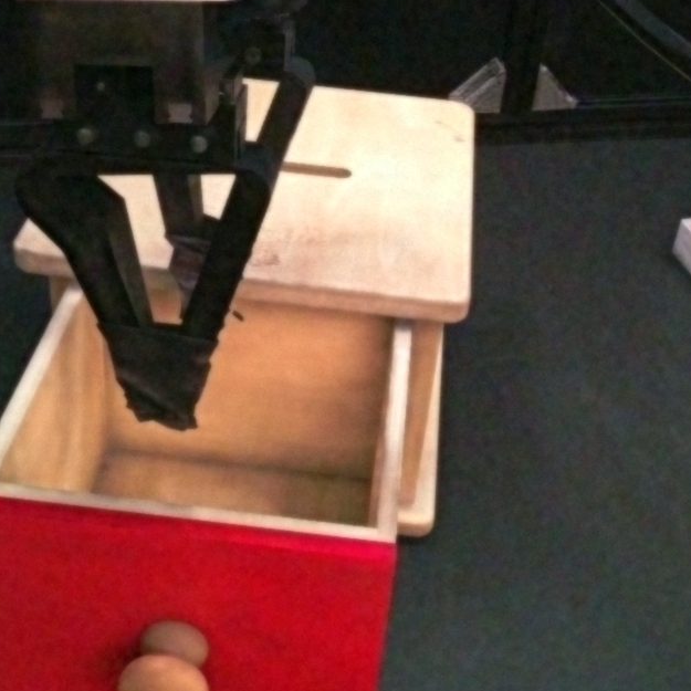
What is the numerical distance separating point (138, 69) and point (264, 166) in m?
0.033

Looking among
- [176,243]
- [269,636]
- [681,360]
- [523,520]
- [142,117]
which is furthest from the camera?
[681,360]

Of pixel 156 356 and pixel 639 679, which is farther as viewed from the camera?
pixel 639 679

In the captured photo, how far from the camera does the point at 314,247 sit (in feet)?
1.269

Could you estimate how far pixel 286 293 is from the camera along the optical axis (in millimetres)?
371

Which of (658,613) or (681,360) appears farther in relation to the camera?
(681,360)

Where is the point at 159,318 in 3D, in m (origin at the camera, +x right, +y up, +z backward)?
(-0.065, 0.009, -0.403)

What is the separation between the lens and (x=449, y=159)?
44.4cm

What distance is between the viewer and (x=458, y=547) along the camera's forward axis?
1.422 ft

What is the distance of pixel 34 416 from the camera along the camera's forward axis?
33.7cm

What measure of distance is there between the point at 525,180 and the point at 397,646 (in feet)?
1.126

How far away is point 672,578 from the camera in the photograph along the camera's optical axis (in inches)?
16.94

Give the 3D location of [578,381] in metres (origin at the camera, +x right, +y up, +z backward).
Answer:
(0.103, -0.016, -0.519)

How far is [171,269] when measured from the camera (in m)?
0.343

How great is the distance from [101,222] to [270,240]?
142 mm

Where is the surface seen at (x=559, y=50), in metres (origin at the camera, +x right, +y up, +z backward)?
(0.129, 0.178, -0.700)

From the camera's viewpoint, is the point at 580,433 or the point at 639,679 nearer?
the point at 639,679

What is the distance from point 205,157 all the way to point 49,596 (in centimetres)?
13.9

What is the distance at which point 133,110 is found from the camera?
0.772 ft

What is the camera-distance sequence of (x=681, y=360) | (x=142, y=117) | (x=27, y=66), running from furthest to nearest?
(x=681, y=360)
(x=142, y=117)
(x=27, y=66)

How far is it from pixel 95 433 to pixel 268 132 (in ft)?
0.484

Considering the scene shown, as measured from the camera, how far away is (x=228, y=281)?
256 mm

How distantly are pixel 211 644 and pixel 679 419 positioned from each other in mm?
262
